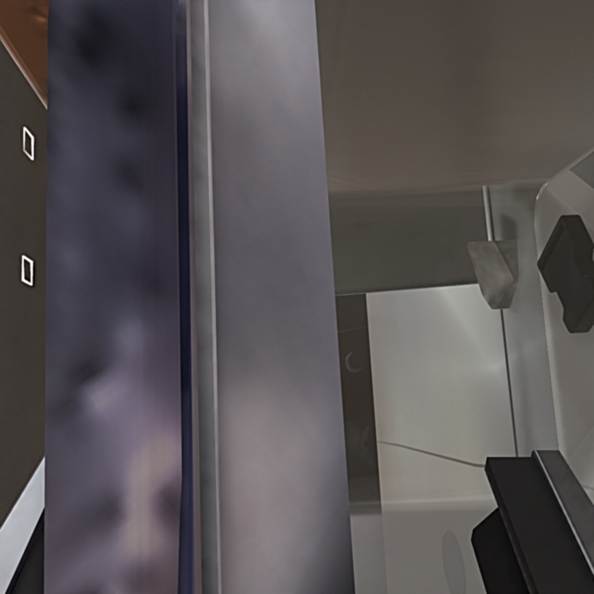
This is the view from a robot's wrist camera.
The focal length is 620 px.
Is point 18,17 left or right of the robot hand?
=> Left.
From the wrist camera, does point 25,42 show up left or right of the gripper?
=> Left.
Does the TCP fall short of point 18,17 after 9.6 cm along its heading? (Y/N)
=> Y.
